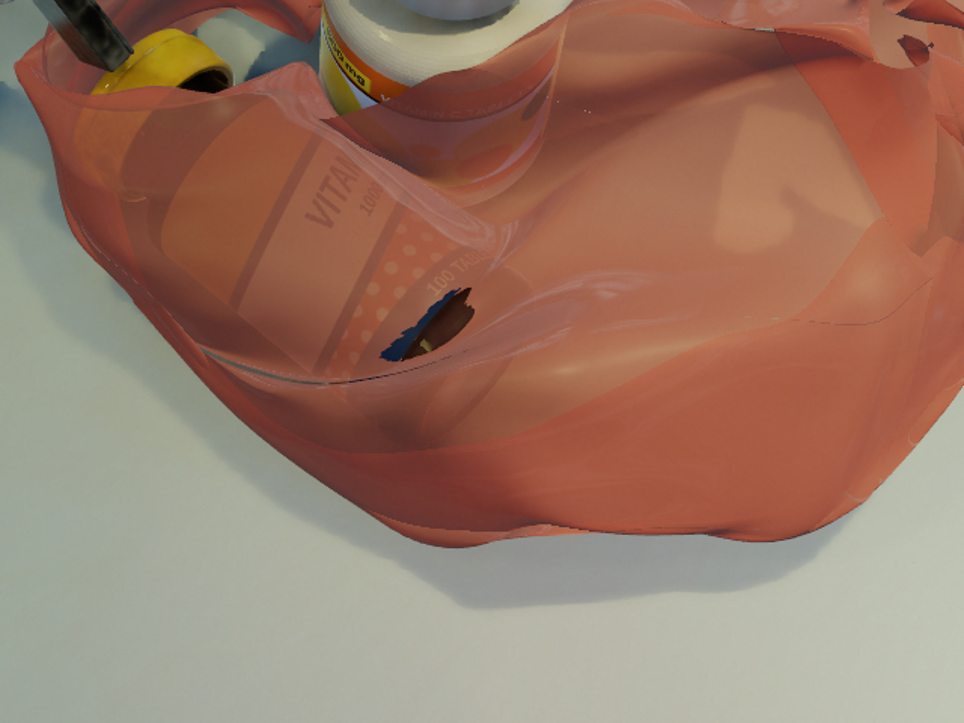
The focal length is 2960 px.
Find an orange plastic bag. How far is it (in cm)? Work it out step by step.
Pixel: (458, 448)
Endpoints: (489, 58), (498, 540)
Apparent span = √((498 − 489)² + (540 − 58)²) = 482 px
Physical span ≈ 10.5 cm
Distance from the camera = focal length × physical span / apparent span = 2960 × 10.5 / 482 = 64.5 cm
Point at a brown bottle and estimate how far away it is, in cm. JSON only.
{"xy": [436, 329], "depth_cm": 64.3}
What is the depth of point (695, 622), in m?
0.673
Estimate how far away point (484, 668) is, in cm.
67.2
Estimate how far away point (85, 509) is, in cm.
68.7
